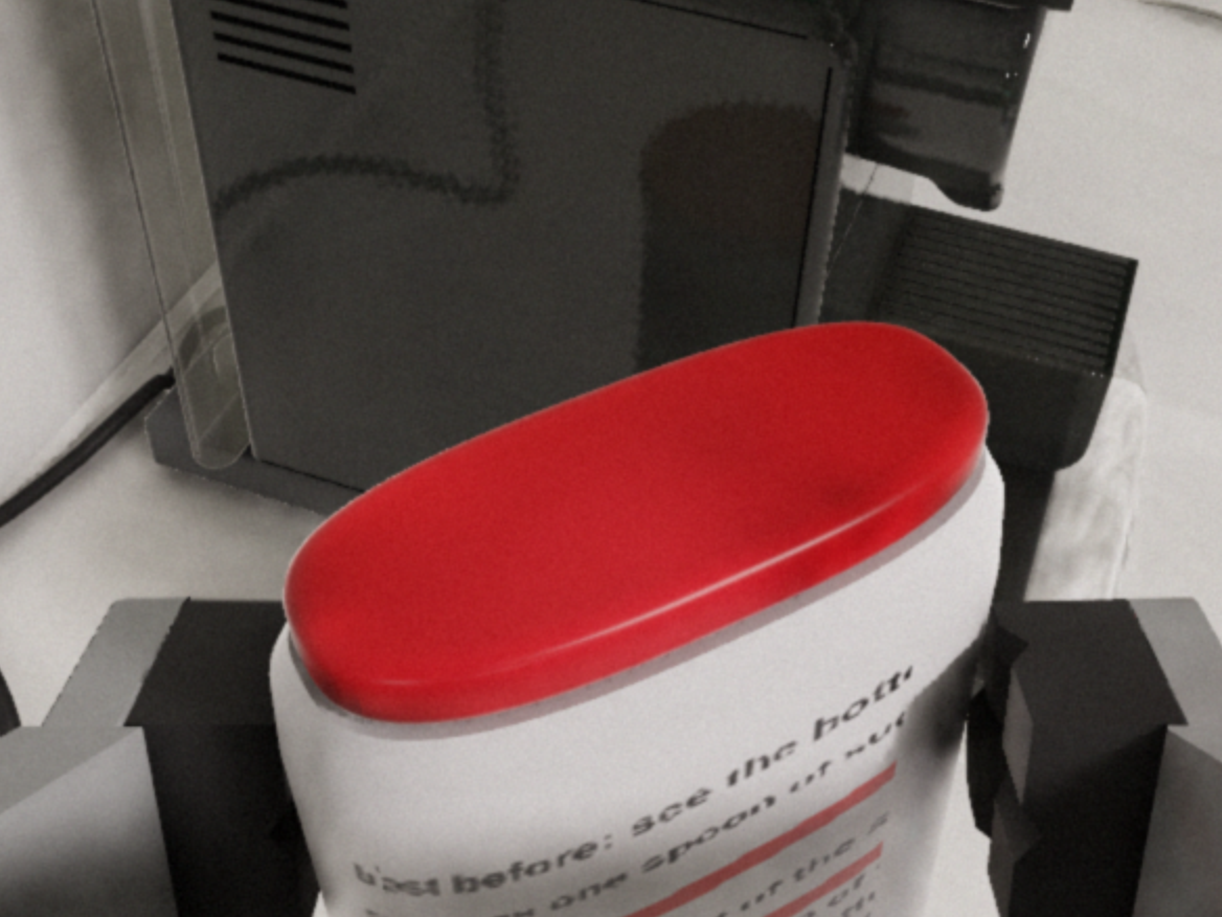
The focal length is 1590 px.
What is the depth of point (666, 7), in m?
0.38
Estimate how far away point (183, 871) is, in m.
0.10
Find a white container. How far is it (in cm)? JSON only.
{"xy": [668, 560], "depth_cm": 8.9}
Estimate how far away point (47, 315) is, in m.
0.56
